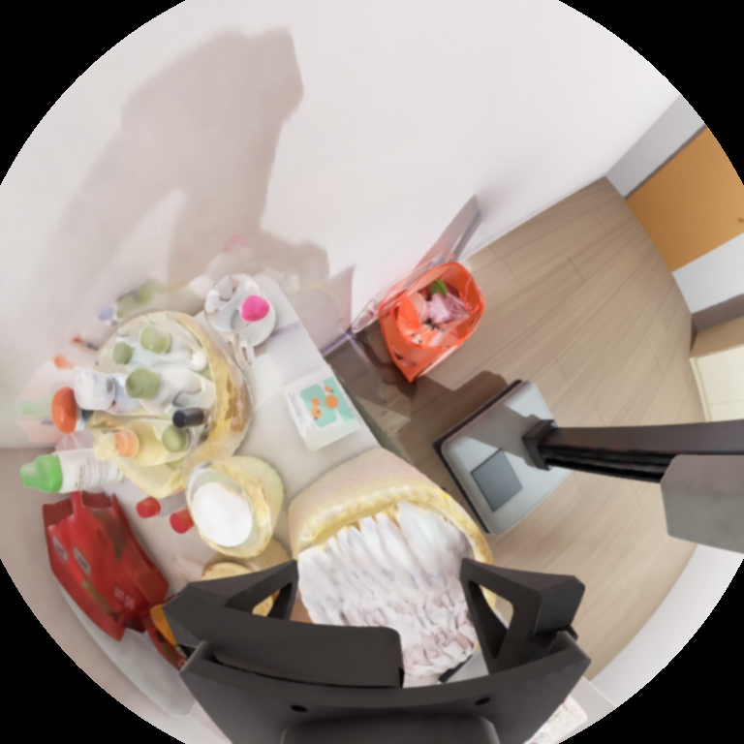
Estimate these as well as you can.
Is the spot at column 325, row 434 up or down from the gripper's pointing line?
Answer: up
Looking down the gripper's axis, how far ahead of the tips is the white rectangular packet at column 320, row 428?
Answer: roughly 13.7 cm
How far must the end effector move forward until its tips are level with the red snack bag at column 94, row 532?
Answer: roughly 8.3 cm
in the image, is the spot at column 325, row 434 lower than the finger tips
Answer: no
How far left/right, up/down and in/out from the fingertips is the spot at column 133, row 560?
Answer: left: 33.5 cm, down: 14.5 cm, forward: 11.8 cm
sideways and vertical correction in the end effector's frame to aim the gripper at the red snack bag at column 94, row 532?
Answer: left: 36.8 cm, down: 9.6 cm
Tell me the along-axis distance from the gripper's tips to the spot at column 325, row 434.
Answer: roughly 13.7 cm
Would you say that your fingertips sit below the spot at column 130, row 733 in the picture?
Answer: no
